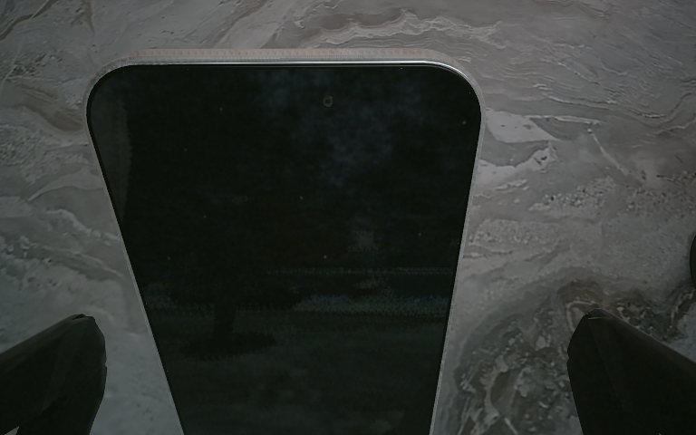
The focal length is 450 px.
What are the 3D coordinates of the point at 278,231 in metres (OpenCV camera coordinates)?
(-0.014, 0.003, 0.090)

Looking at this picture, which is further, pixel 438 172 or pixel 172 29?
pixel 172 29

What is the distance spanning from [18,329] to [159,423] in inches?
2.89

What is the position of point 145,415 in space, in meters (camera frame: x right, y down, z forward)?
(-0.078, 0.076, 0.172)

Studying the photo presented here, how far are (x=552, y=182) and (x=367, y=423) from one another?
0.505 ft

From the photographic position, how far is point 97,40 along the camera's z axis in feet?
0.83

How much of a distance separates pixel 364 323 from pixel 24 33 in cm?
27.4

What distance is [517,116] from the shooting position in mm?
237

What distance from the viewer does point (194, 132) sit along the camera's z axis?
0.08 metres

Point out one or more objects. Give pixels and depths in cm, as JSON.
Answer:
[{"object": "black phone", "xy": [267, 267], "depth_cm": 9.5}]

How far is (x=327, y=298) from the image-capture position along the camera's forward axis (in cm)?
10.0

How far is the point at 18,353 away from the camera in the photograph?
0.218 ft

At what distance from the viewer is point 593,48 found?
25.9 cm

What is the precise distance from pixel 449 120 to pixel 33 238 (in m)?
0.20

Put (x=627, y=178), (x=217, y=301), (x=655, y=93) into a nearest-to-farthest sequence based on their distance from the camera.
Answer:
(x=217, y=301) < (x=627, y=178) < (x=655, y=93)

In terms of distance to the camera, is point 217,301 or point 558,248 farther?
point 558,248

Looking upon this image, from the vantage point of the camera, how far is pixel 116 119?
0.253 feet

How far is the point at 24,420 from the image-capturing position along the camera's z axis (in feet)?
0.21
